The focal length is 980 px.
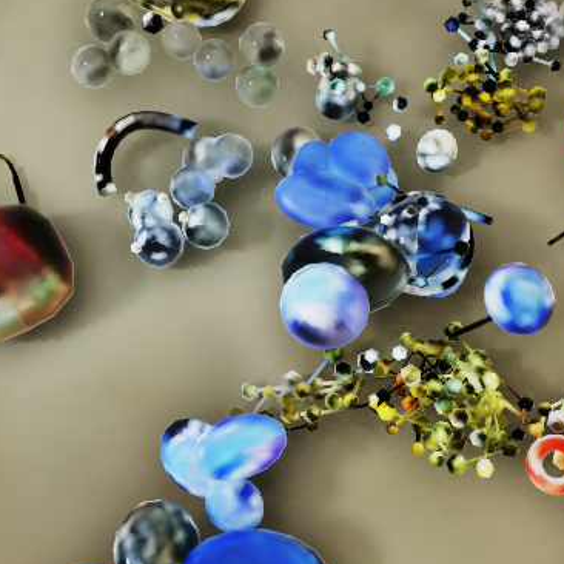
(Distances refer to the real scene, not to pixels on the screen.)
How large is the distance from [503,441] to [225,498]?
0.040 m

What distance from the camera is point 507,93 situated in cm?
15.7

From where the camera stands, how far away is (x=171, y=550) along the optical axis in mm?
130

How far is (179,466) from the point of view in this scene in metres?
0.139

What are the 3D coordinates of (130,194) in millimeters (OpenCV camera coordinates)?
(-23, -13, 147)

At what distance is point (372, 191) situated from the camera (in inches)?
5.92

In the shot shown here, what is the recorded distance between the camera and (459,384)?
0.143m

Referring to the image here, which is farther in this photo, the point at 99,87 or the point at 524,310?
the point at 99,87

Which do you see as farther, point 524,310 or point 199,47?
point 199,47

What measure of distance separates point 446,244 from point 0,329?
65 millimetres

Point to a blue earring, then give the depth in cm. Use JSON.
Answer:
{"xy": [198, 443], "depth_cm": 13.3}

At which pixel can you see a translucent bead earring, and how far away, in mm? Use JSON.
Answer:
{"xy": [110, 11], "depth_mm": 156}

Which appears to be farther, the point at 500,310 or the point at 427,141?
the point at 427,141

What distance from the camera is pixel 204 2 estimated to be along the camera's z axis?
159 millimetres

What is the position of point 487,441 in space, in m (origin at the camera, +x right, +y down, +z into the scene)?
(0.029, 0.023, 0.140)

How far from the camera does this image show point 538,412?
0.148 m

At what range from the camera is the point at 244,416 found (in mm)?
133

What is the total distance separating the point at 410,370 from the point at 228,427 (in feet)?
0.095

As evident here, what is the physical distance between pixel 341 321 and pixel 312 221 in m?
0.019
